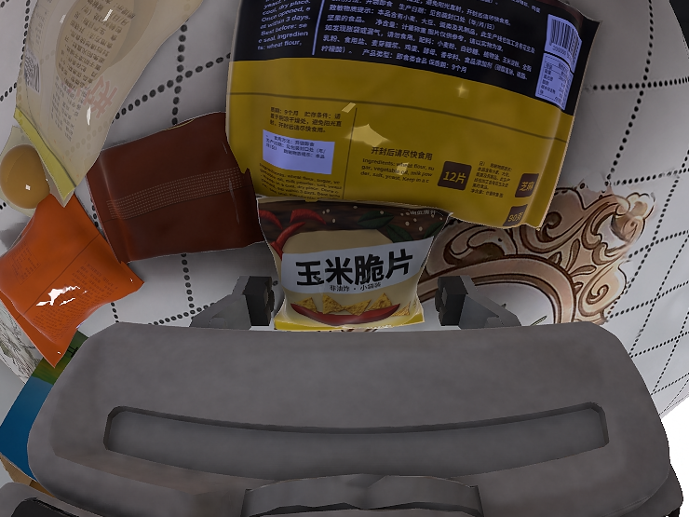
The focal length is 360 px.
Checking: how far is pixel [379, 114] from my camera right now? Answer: 4.9 inches.
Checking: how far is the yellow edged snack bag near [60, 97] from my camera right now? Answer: 4.1 inches.
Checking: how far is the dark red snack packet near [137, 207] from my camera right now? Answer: 5.7 inches.
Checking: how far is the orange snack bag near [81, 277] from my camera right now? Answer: 6.1 inches.
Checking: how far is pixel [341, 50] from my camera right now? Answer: 4.4 inches.
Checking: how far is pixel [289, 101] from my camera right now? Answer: 4.8 inches.
